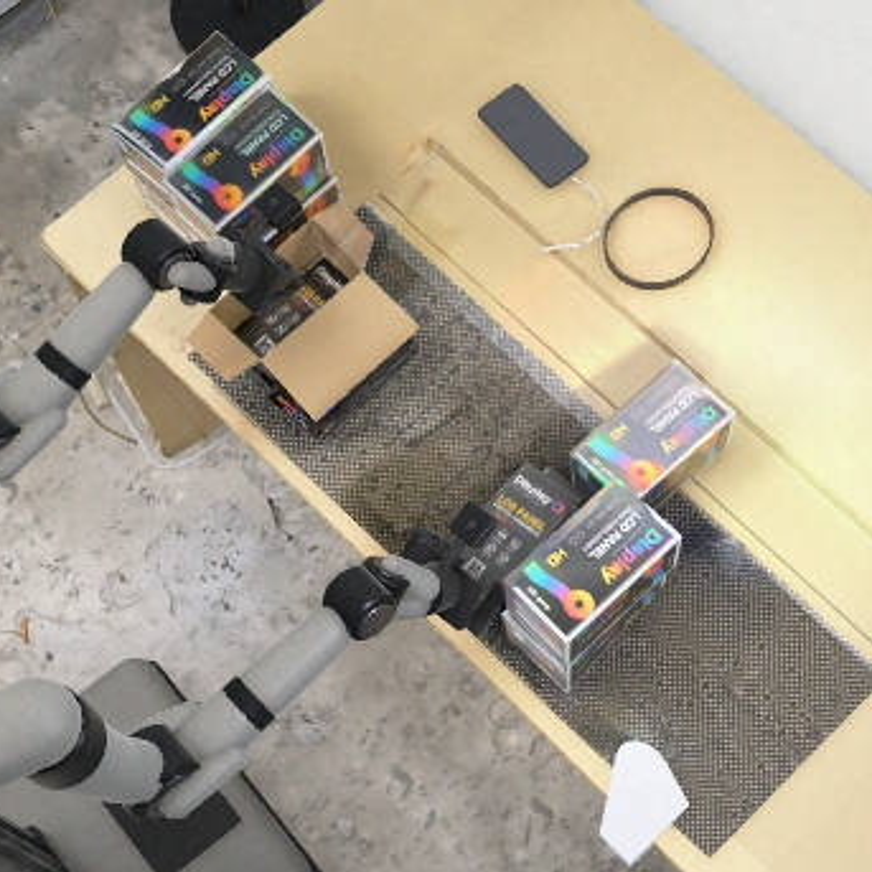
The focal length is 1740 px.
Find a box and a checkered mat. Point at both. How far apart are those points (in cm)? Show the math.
Box: at (184, 113), depth ≈ 214.2 cm
Checkered mat: at (708, 695), depth ≈ 209.2 cm
Offset across the image ≈ 95.7 cm
Depth offset = 214.2 - 209.2 = 5.0 cm
Total distance = sqrt(offset across the image^2 + depth offset^2) = sqrt(95.7^2 + 5.0^2) = 95.8 cm
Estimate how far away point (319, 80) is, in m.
2.389
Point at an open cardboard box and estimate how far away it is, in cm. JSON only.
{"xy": [341, 357], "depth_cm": 216.1}
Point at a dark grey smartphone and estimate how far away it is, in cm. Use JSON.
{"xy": [519, 123], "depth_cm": 234.6}
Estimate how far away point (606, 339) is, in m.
2.259
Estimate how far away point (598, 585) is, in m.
1.928
